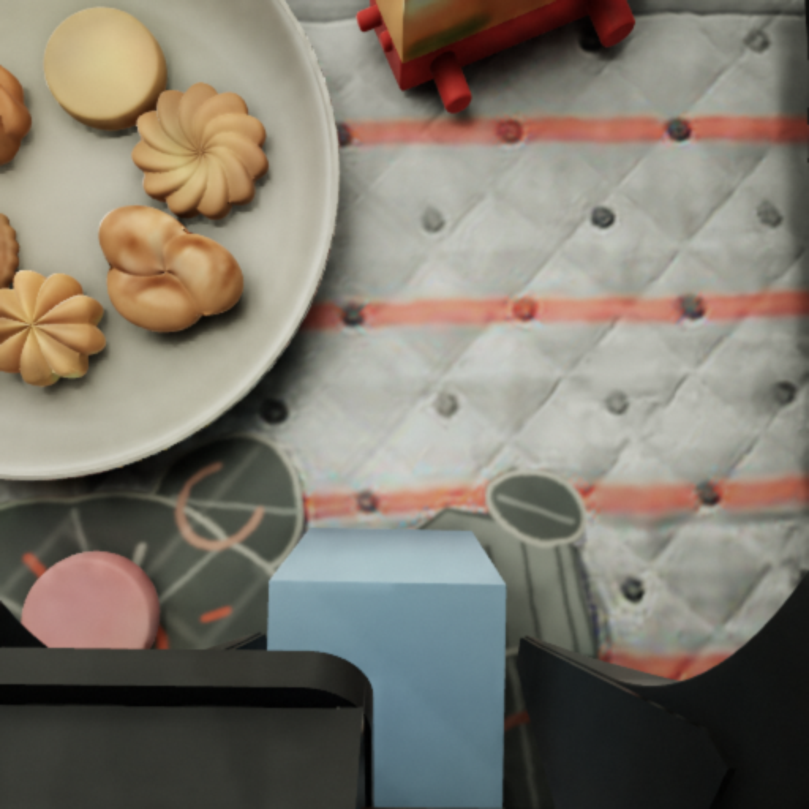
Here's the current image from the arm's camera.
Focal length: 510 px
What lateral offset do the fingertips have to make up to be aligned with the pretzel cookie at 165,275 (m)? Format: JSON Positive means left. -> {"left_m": 0.08}
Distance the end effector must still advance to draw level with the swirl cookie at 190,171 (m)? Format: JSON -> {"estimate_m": 0.09}
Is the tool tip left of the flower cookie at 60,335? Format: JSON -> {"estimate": false}
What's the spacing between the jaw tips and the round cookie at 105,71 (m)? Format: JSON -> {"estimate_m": 0.21}
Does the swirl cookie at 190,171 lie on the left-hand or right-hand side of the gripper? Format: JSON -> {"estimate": "left"}
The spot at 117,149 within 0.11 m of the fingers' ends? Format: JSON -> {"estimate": false}
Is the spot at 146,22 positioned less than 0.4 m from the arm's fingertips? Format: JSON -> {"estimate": true}
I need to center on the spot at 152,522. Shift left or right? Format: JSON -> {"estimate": "left"}
